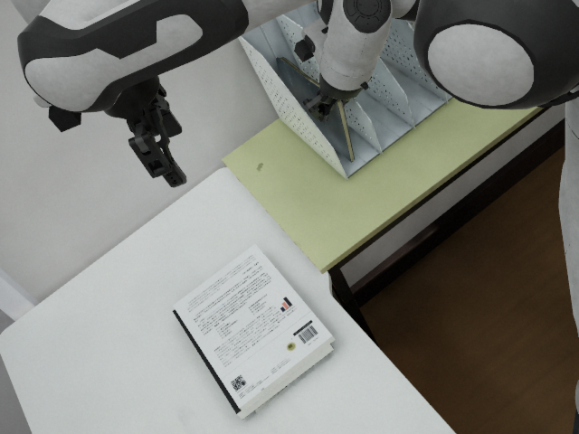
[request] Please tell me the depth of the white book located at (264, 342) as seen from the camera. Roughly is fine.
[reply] 1.3 m
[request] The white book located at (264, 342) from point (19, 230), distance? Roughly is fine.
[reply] 0.5 m
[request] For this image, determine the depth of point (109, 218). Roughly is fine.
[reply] 1.6 m
